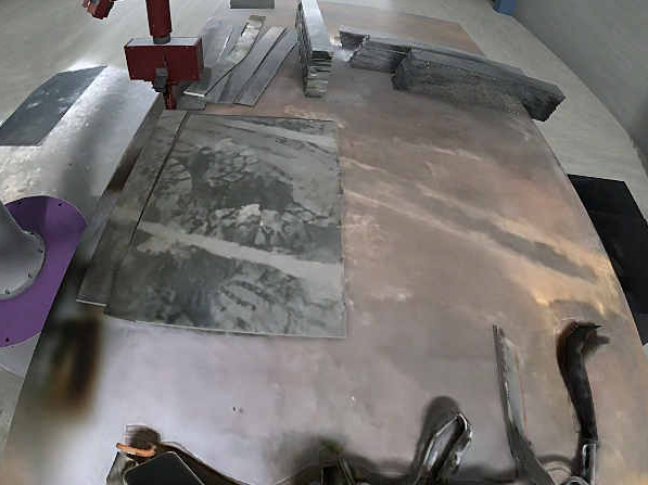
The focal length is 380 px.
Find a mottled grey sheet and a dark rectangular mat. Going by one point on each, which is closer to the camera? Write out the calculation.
Mottled grey sheet: at (227, 215), depth ~ 61.6 cm
Dark rectangular mat: at (24, 130), depth ~ 183.5 cm
Depths: 61.6 < 183.5
Closer to the camera: mottled grey sheet
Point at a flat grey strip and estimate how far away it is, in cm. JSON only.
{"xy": [89, 291], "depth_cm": 49.8}
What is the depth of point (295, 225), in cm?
61.2
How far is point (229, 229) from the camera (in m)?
0.60
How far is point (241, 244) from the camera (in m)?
0.58
